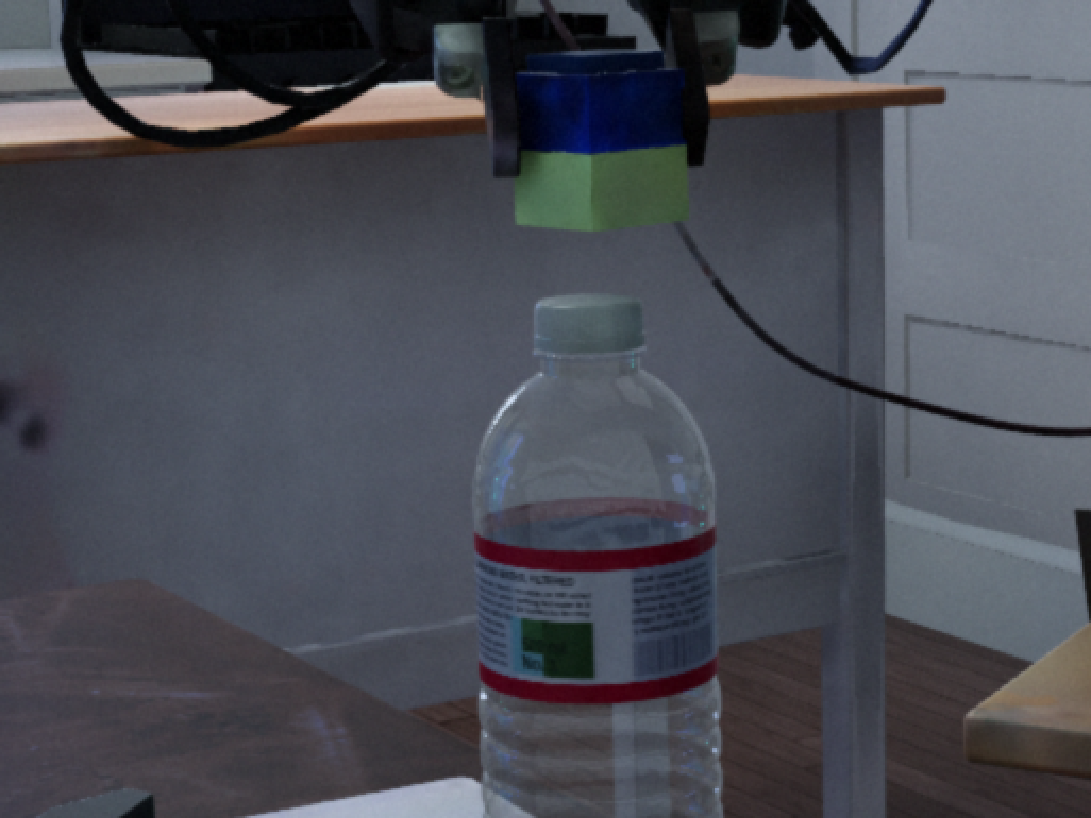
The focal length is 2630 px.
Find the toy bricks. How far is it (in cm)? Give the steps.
Location: (624, 137)
Endpoints: (601, 49), (601, 231)
Apparent span = 231 - 49 = 182 px
True span ≈ 4.5 cm
Depth = focal length * true span / apparent span = 2630 * 4.5 / 182 = 65.0 cm
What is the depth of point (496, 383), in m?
2.251
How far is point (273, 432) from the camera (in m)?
2.140
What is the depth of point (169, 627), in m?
1.151
